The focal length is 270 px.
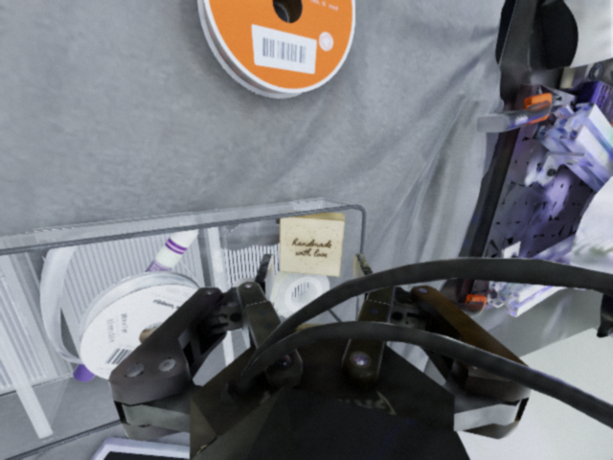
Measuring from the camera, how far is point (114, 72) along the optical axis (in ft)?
0.538

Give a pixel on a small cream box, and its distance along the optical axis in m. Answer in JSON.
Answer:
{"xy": [313, 255], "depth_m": 0.222}

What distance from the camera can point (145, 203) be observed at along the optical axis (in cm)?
19.3

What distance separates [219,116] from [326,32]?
0.092 meters

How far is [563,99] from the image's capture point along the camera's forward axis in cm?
32.9

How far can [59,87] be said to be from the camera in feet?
0.512

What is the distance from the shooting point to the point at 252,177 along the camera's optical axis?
8.44 inches

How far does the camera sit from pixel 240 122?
0.202m

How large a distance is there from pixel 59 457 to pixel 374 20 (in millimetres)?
440

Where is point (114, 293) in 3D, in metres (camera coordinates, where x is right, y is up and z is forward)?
(-0.123, -0.041, 0.173)

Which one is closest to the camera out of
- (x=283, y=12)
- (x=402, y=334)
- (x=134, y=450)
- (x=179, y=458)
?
(x=402, y=334)

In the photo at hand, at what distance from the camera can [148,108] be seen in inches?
7.01

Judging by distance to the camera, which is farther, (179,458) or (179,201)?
(179,458)

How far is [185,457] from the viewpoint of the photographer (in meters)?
0.267

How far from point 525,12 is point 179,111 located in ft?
1.176

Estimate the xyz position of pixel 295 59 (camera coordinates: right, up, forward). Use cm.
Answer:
(-0.7, 11.2, 17.8)

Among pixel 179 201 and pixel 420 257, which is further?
pixel 420 257

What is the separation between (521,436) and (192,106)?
122.9cm
